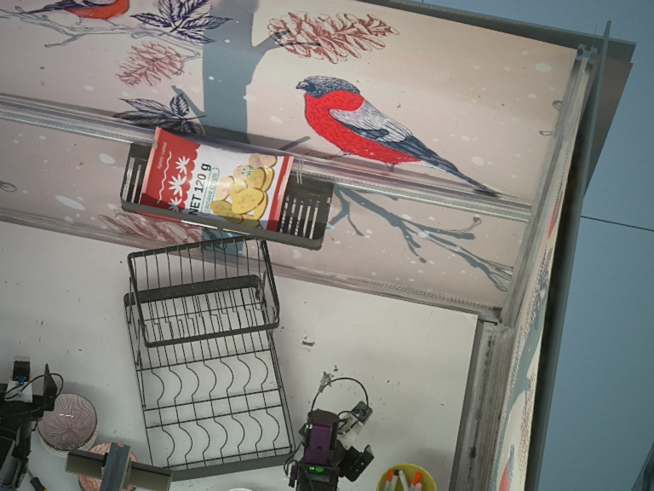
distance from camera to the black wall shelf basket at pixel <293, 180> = 15 ft
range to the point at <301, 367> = 16 ft
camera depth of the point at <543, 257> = 13 ft
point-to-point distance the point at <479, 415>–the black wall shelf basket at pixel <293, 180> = 2 ft
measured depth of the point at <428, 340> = 16 ft
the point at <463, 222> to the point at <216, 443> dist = 2 ft
